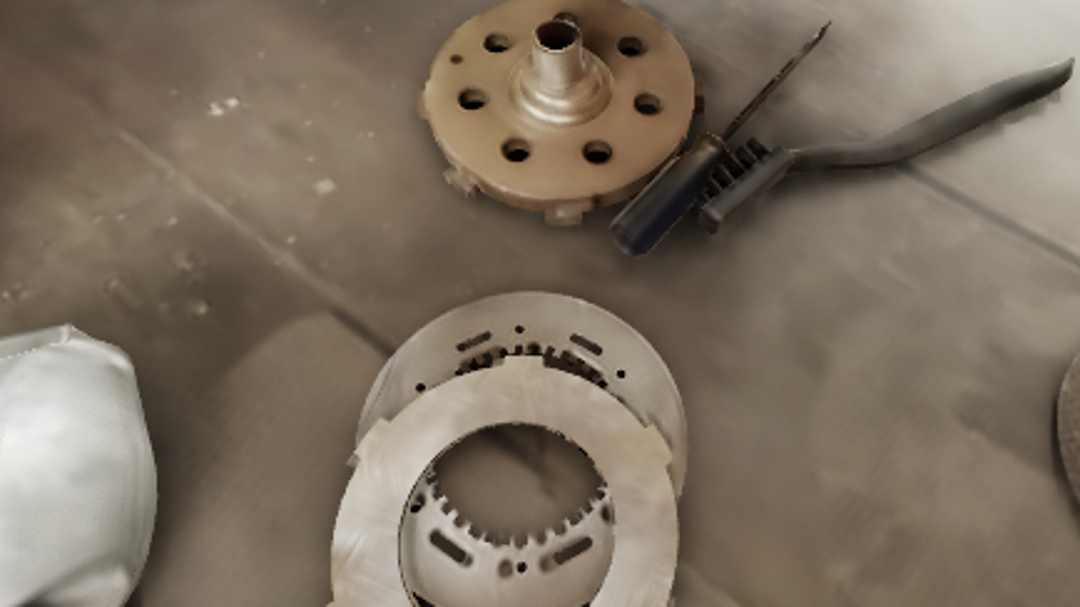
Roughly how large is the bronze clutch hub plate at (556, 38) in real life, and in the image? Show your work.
Physical size ~ 10.3 cm
Opposite edges: (447, 161), (676, 41)
Size in the image = sqrt((676 - 447)**2 + (161 - 41)**2) = 259 px
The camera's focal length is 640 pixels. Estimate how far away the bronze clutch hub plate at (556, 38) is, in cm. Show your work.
Distance = focal length * physical size / size in the image = 640 * 10.3 / 259 = 25.5 cm
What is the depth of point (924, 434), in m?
0.205
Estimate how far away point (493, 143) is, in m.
0.235
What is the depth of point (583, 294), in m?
0.222
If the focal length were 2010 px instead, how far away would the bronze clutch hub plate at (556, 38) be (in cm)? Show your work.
Distance = focal length * physical size / size in the image = 2010 * 10.3 / 259 = 79.9 cm
